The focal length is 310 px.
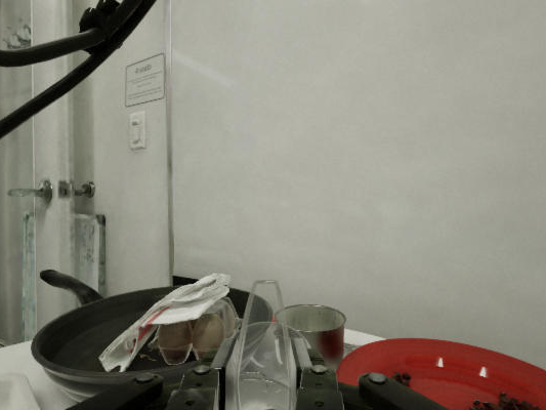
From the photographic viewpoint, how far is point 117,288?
1062mm

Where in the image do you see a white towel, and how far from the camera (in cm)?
(208, 288), 41.1 cm

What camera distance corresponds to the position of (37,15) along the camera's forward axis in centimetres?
105.2

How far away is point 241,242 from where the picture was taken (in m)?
0.779

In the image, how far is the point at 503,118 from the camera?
1.652 ft

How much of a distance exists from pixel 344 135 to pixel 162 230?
2.013 ft

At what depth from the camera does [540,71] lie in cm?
47.9

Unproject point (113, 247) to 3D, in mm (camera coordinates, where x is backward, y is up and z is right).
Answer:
(-1069, -147, -556)

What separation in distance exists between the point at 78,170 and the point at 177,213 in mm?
564

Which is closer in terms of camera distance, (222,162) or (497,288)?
(497,288)

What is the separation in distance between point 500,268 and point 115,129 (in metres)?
1.124

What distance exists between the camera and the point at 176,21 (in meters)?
0.880

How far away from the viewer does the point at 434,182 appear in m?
0.556

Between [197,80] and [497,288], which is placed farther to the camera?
[197,80]

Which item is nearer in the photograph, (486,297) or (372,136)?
(486,297)

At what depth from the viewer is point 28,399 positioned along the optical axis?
1.007 ft

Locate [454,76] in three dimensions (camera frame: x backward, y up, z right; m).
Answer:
(-0.537, 0.225, 0.317)

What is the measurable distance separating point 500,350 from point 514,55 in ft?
1.585
